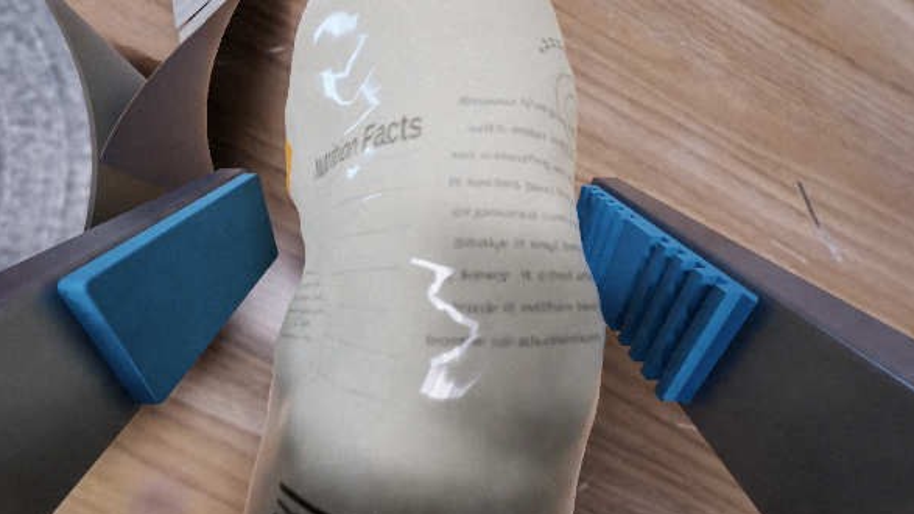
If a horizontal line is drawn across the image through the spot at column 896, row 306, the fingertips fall above it.
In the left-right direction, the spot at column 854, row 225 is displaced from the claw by 18.5 cm to the right.
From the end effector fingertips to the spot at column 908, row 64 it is 25.2 cm.
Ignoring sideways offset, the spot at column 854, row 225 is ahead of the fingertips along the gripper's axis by 5.3 cm.
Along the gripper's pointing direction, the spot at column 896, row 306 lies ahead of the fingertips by 3.4 cm.
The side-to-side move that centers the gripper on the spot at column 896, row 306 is 20.3 cm to the right.
